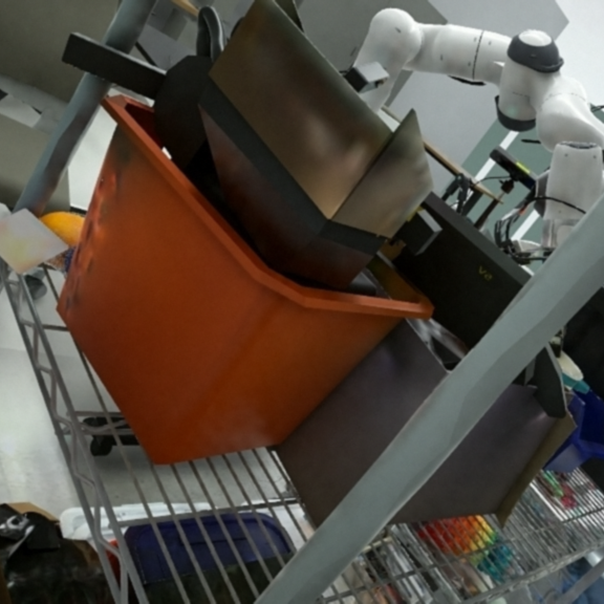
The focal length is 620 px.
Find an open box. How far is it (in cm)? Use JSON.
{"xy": [260, 195], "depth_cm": 42.1}
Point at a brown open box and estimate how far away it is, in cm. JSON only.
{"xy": [290, 68], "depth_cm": 38.1}
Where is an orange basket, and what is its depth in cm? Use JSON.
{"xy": [262, 351], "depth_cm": 47.0}
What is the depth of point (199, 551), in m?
0.94
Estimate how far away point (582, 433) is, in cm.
113.9
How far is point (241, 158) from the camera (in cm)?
41.6
